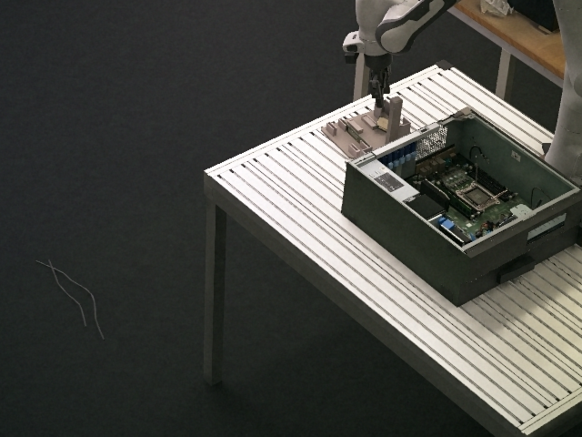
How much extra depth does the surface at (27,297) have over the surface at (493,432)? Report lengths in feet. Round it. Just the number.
4
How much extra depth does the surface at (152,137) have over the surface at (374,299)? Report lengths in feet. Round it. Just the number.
6
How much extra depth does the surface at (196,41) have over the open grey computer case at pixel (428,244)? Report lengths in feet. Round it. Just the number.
7
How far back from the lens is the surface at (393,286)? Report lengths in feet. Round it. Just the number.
14
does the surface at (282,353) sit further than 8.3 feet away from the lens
yes
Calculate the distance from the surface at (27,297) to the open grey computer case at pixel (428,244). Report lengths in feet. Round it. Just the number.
5
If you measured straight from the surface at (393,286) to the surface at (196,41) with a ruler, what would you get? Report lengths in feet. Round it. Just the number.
8
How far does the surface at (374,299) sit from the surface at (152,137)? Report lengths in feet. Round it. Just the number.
6
